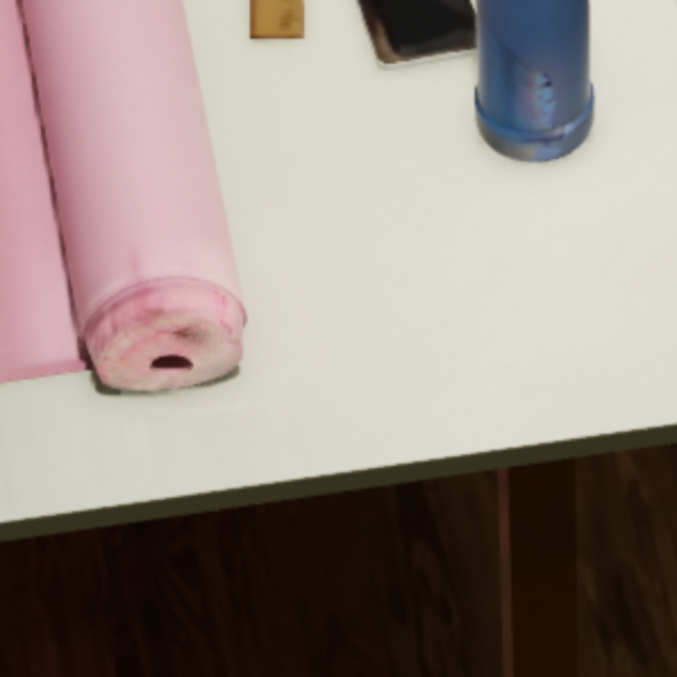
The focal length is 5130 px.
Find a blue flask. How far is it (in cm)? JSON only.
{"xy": [525, 123], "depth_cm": 403.7}
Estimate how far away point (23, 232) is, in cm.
402.3
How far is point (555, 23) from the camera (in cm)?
396.1
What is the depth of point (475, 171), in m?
4.066
